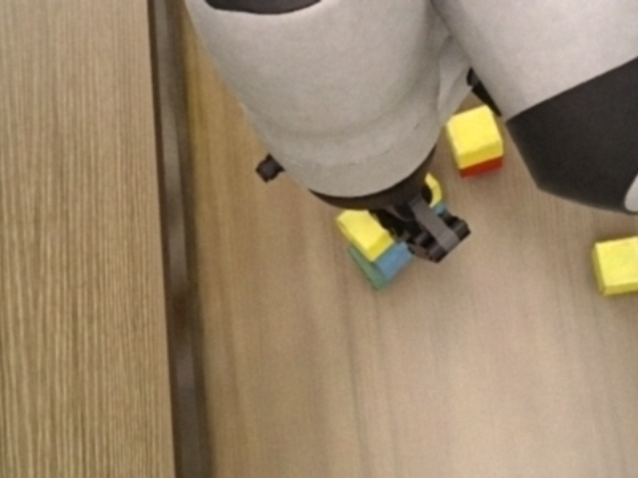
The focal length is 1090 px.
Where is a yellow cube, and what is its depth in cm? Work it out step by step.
Pixel: (469, 149)
Edge pixels: (450, 144), (498, 128)
Apparent size = sqrt((498 - 450)**2 + (144 - 128)**2) = 51 px
True size ~ 3.3 cm
Depth = focal length * true size / apparent size = 1090 * 3.3 / 51 = 70.5 cm
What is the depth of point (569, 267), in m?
0.742
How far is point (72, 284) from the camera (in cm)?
64.4
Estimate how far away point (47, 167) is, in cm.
66.5
